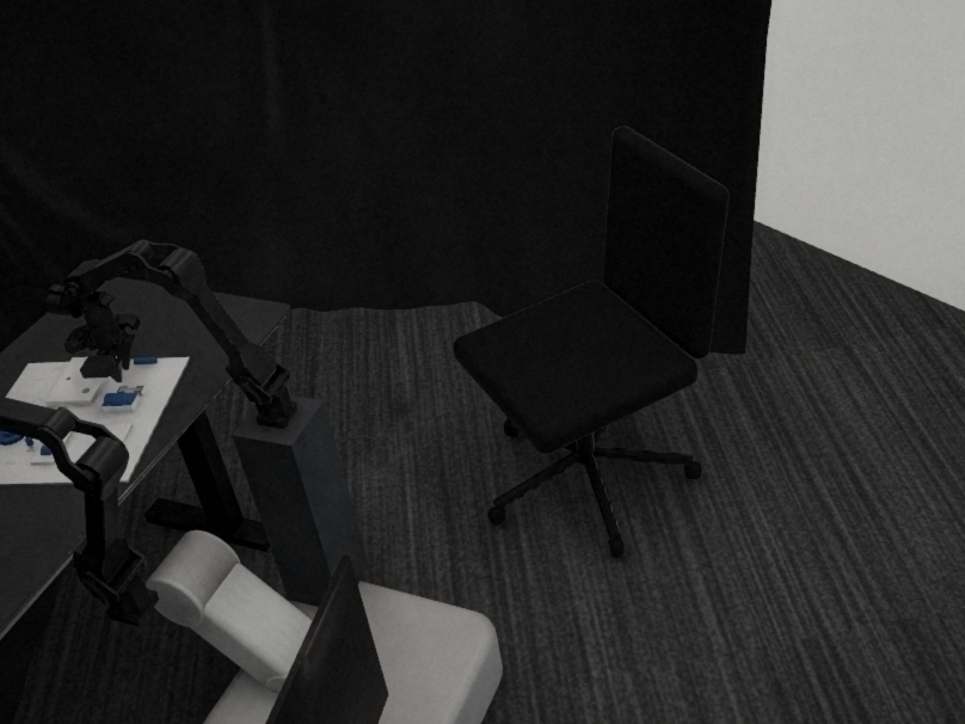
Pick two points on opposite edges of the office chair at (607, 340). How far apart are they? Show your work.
True size ~ 61.4 cm
Edges: (477, 328), (709, 351)
Size in the image = sqrt((709 - 477)**2 + (351 - 328)**2) = 233 px
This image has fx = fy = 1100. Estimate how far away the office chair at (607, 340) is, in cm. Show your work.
Depth = focal length * true size / size in the image = 1100 * 61.4 / 233 = 289.9 cm
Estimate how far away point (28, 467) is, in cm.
222.5
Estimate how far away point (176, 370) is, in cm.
244.0
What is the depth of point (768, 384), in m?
3.33
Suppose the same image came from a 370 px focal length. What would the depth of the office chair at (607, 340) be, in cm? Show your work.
Depth = focal length * true size / size in the image = 370 * 61.4 / 233 = 97.5 cm
